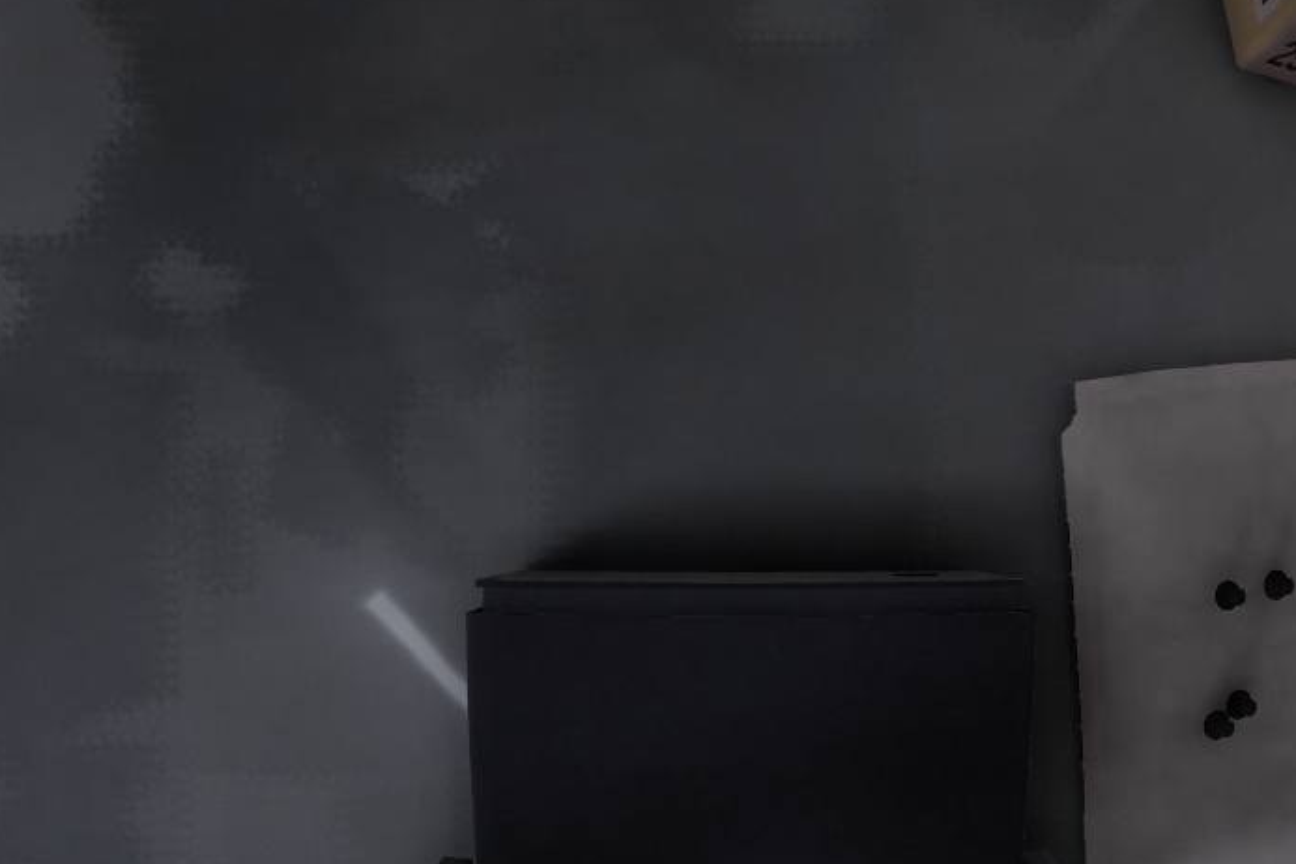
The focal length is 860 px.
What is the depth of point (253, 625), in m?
0.13
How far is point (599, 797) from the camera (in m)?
0.10
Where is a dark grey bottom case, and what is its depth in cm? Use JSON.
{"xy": [782, 593], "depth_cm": 10.2}
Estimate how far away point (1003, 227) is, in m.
0.13
